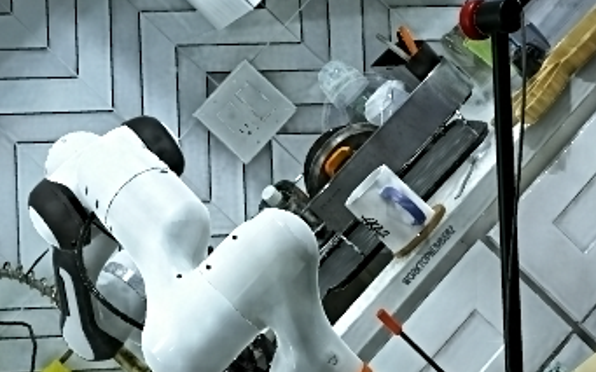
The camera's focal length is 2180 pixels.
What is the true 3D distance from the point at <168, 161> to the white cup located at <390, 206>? 33 centimetres
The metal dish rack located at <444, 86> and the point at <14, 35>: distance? 77 centimetres
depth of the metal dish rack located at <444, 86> 317 centimetres
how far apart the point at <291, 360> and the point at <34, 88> 109 centimetres
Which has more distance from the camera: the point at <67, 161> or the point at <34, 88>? the point at <34, 88>
